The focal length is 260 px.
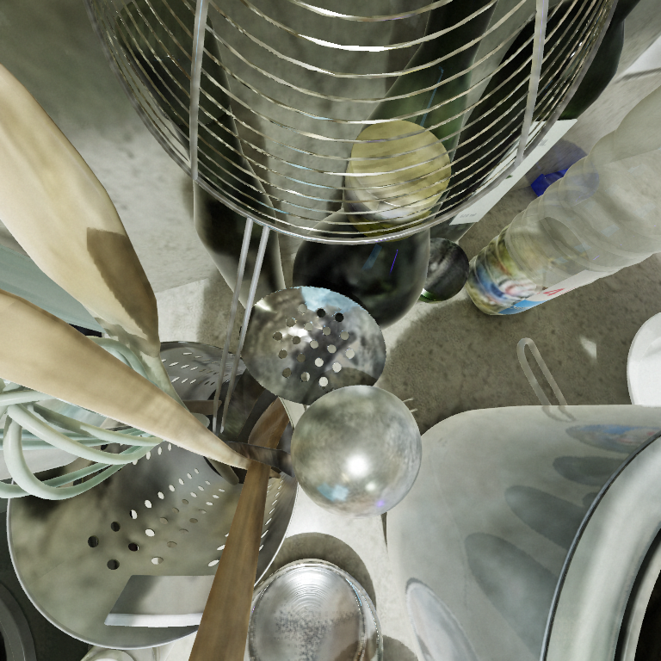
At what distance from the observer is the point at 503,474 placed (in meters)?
0.146

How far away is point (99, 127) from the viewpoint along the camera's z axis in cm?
14.7

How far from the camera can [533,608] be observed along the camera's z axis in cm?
9.5

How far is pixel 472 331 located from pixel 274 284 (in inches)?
10.28

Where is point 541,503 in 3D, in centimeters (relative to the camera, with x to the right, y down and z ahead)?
(9.5, 7.7, 11.6)

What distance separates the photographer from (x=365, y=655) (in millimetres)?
243

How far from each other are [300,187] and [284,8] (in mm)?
116

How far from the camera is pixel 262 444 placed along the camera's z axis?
7.75 inches

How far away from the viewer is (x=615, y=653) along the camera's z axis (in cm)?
8.4

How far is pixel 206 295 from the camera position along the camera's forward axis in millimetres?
322

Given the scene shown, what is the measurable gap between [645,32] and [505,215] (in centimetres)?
18.7

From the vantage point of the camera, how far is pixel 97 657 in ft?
0.512

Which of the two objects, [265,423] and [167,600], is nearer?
[167,600]

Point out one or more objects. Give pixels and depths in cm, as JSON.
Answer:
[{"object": "steel ladle", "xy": [365, 467], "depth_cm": 9.1}, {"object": "wire sieve", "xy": [104, 43], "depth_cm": 7.4}, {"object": "teal whisk", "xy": [26, 416], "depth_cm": 5.7}, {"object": "steel skimmer", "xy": [365, 333], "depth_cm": 12.3}, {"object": "wooden spoon", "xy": [79, 373], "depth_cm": 3.0}]

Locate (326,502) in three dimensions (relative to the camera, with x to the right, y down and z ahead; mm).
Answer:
(-1, 64, 96)

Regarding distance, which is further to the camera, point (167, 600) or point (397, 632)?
point (397, 632)

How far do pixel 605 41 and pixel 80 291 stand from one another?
302 millimetres
